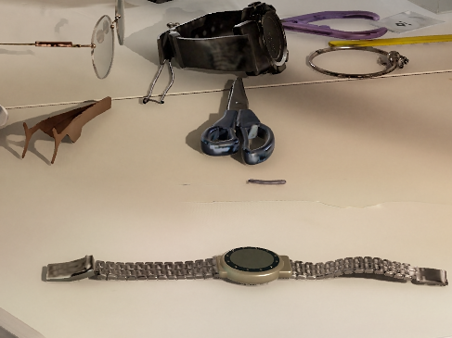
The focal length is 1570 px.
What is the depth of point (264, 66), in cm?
110.5
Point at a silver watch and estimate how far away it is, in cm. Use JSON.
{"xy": [246, 270], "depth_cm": 82.5}
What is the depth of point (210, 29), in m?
1.166
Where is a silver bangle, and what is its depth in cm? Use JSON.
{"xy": [400, 59], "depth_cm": 115.4}
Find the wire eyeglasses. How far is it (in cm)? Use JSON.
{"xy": [100, 57], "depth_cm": 108.7}
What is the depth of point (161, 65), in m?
1.127
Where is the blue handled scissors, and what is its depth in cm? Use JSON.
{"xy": [230, 129], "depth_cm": 100.3}
